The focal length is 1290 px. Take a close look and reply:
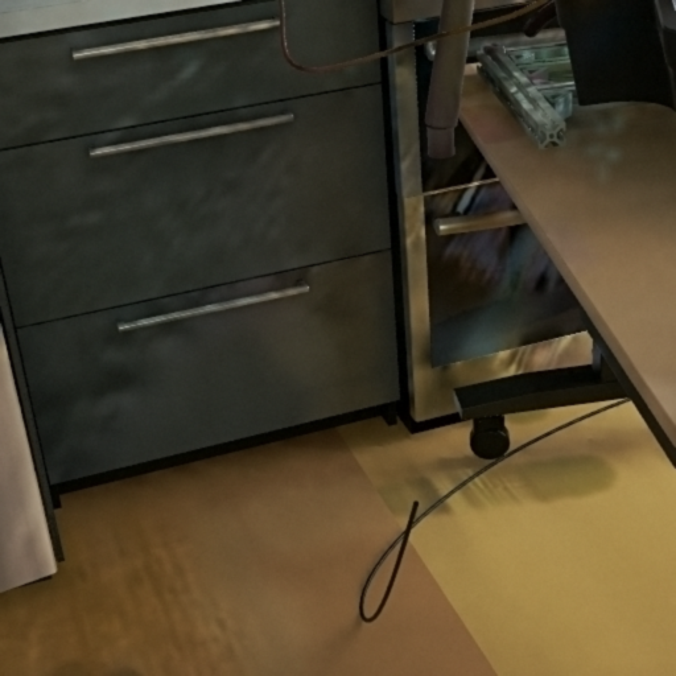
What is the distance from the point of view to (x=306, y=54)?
2090mm

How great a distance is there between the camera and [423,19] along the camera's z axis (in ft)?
6.813

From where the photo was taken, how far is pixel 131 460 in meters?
2.315

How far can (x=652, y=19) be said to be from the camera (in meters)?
1.591

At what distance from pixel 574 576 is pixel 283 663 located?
49.2cm

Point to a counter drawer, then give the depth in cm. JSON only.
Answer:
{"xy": [300, 177], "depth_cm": 218.1}

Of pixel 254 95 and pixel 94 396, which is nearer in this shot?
pixel 254 95

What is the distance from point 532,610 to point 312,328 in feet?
2.114

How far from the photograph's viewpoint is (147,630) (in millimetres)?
2028

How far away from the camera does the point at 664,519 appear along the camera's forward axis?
2.179 meters

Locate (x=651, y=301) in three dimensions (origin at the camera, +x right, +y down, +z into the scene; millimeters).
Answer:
(307, -36, 1262)

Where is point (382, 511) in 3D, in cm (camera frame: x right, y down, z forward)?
(7.7, 30.4, 225.7)

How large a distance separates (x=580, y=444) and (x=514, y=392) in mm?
208

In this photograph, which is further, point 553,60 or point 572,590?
point 572,590

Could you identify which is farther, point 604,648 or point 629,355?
point 604,648

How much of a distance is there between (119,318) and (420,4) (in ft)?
2.357

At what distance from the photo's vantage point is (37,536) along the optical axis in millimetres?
2059

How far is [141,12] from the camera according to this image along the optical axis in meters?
1.959
